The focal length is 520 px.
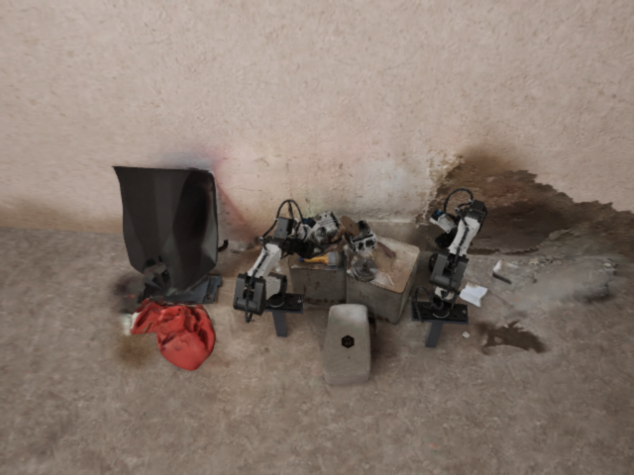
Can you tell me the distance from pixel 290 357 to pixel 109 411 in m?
0.737

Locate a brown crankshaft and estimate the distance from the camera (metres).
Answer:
[344,222], 2.065 metres

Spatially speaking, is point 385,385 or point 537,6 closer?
point 537,6

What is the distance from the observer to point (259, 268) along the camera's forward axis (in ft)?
5.557

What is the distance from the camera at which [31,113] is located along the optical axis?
6.615 feet

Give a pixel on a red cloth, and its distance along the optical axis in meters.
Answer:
(188, 346), 2.145 meters

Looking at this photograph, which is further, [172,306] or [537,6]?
[172,306]

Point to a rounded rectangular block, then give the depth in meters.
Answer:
(344, 355), 2.046 meters

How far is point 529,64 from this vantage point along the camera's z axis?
5.374 feet

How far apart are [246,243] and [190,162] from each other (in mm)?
541

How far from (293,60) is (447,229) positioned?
789mm

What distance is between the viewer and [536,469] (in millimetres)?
1867

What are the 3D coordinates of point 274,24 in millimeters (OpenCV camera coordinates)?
(-130, -658, 1616)

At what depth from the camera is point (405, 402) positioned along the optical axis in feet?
6.667

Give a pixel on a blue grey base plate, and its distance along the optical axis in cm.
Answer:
(207,283), 237.9 cm

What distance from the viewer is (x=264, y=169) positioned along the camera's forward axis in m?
2.135

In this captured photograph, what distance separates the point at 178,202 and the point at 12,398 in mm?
1025

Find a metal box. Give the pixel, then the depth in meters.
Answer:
(399, 281), 2.062 meters

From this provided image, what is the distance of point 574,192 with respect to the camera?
6.762ft

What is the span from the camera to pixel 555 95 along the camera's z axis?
171.7 cm

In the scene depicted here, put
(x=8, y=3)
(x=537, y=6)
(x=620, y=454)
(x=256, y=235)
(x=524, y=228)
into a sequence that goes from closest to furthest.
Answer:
1. (x=537, y=6)
2. (x=8, y=3)
3. (x=620, y=454)
4. (x=524, y=228)
5. (x=256, y=235)

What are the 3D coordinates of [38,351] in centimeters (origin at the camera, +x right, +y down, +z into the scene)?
(-118.3, 48.5, 222.5)
